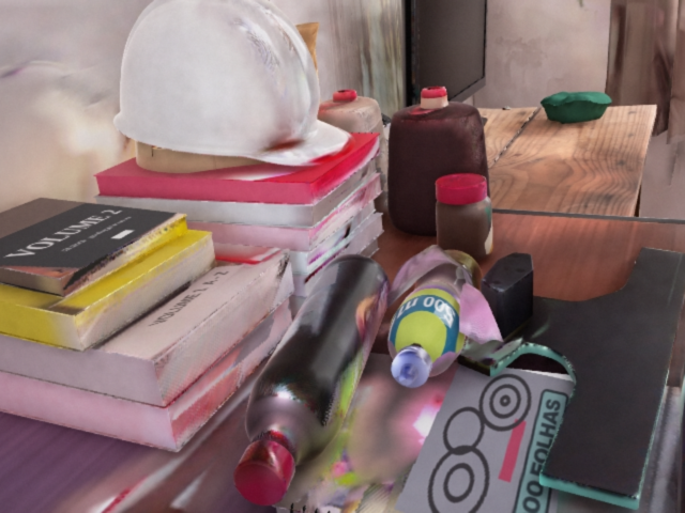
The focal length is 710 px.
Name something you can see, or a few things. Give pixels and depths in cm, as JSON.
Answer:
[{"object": "pale pink book", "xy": [154, 357], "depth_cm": 50.9}, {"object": "black brown book", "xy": [13, 252], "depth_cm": 59.9}, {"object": "green cloth", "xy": [568, 106], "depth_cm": 166.6}, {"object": "white hard hat", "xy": [231, 70], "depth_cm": 71.2}, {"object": "black bottle", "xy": [332, 330], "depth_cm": 56.2}, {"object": "red book", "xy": [275, 176], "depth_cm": 71.8}]

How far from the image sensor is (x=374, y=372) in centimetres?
60.6

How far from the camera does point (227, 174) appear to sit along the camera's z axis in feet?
2.438

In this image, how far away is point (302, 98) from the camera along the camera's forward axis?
0.751 meters

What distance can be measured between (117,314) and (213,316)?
7.5cm

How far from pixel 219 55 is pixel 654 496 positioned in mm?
543

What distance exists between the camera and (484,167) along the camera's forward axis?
2.979 feet

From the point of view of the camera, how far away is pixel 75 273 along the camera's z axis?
0.550 meters

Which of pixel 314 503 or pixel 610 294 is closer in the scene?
pixel 314 503

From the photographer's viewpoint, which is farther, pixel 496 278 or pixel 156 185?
pixel 156 185

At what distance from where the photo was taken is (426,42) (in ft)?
4.789

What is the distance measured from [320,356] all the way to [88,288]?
19.4cm

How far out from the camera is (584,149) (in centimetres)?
149.1

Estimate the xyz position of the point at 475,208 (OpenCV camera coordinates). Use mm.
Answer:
(152, -54, 810)

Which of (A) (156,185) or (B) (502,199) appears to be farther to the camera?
(B) (502,199)

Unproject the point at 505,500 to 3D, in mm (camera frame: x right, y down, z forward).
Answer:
(104, 155, 453)

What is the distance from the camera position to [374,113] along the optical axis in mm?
941

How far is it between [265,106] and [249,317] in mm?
233
